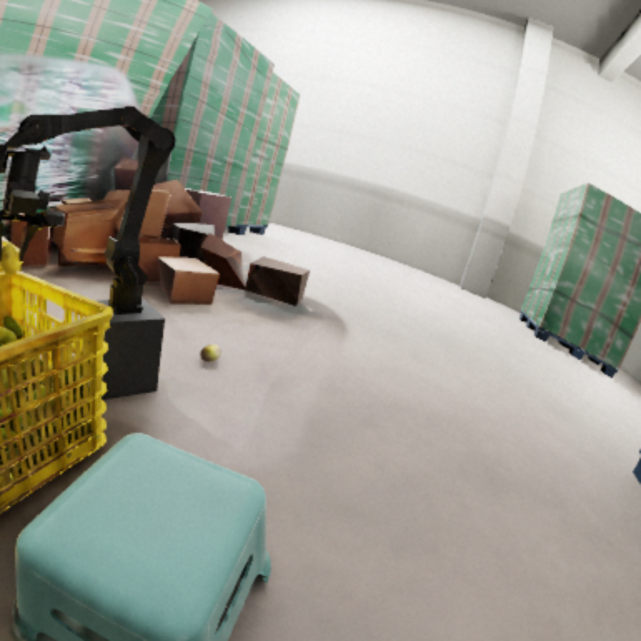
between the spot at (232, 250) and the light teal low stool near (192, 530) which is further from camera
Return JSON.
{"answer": "spot at (232, 250)"}
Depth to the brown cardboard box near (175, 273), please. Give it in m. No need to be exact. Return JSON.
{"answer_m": 1.41}
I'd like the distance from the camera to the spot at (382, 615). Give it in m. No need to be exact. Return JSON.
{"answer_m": 0.46}
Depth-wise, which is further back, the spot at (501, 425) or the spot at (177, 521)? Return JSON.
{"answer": "spot at (501, 425)"}
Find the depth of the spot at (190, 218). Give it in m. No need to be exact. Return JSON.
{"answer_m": 2.15}
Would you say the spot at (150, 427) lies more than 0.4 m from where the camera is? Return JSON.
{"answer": true}
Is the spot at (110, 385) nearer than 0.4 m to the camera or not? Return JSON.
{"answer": false}
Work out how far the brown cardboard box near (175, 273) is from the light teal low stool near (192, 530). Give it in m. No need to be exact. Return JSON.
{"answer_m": 1.22}
